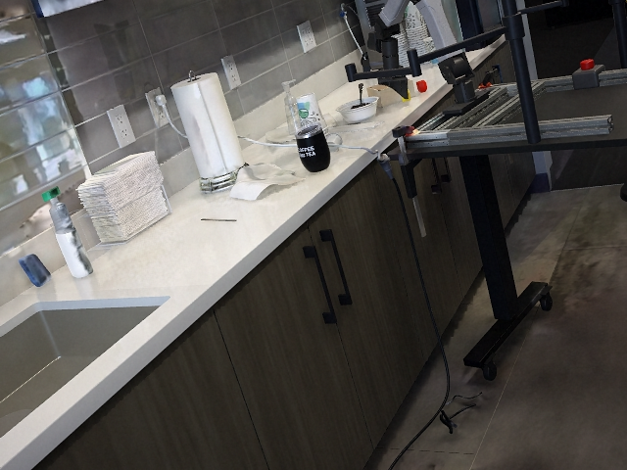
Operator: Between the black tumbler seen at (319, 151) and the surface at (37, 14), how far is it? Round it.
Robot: ~3ft
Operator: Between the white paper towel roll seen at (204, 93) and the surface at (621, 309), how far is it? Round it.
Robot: ~5ft
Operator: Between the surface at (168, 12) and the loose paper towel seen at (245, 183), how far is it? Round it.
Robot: ~2ft
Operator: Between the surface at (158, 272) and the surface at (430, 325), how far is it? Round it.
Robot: ~4ft
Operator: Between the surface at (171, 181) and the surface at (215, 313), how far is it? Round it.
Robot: ~3ft
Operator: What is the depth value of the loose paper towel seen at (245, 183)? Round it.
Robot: Its depth is about 7ft.
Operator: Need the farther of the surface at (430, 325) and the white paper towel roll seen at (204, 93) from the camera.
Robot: The surface at (430, 325) lies farther out.
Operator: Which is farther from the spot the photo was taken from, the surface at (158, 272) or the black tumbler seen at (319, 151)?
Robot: The black tumbler seen at (319, 151) sits farther back.
